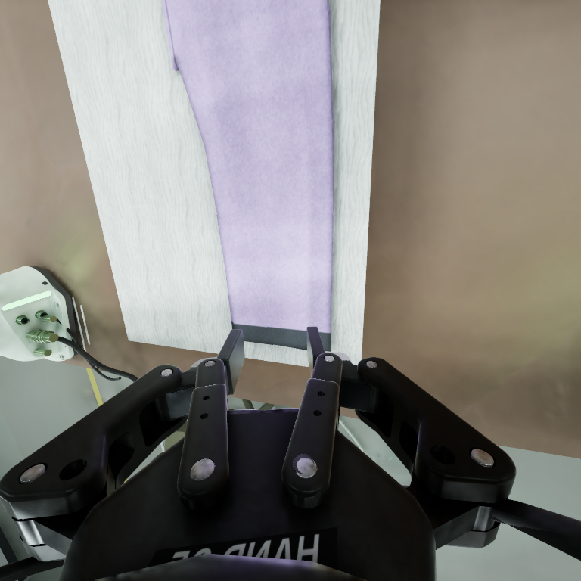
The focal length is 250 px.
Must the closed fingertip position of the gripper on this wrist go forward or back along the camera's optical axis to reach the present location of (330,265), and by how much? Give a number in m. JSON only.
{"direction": "forward", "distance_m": 0.092}

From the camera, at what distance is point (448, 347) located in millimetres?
337

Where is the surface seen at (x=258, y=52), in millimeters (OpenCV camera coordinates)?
(-29, -215, 222)

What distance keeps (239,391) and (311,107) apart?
0.46 metres

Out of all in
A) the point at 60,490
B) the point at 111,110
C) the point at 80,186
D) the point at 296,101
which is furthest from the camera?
the point at 80,186

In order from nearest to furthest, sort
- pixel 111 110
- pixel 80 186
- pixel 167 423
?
1. pixel 167 423
2. pixel 111 110
3. pixel 80 186

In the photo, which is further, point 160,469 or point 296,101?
point 296,101

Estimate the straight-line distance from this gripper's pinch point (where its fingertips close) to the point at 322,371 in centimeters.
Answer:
6.3

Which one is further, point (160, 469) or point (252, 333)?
point (252, 333)

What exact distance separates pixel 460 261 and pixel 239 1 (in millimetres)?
348

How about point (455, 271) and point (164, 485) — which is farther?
point (455, 271)

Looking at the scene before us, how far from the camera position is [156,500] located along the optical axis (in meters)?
0.06

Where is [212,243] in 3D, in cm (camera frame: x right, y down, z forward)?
(-9.5, -5.7, 30.0)

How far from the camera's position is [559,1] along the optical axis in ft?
0.74

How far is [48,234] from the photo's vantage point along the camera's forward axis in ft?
1.68

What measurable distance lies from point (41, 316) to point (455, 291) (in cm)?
74.7

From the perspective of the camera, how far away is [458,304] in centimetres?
31.9

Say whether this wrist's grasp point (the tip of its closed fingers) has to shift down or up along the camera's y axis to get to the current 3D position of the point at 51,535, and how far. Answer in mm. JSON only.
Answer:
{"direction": "down", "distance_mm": 30}

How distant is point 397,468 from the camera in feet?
4.15

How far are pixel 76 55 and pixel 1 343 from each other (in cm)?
51.6

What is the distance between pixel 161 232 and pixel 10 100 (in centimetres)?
45.4

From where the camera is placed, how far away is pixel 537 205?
269 mm

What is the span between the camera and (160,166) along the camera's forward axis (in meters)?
0.29

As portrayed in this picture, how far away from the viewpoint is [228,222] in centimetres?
27.6

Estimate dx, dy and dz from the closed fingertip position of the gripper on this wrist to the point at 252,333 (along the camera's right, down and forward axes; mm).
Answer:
(-38, 22, 145)

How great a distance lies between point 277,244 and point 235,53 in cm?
17.8

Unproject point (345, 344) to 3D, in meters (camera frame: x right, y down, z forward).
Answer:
(0.064, 0.063, 0.285)
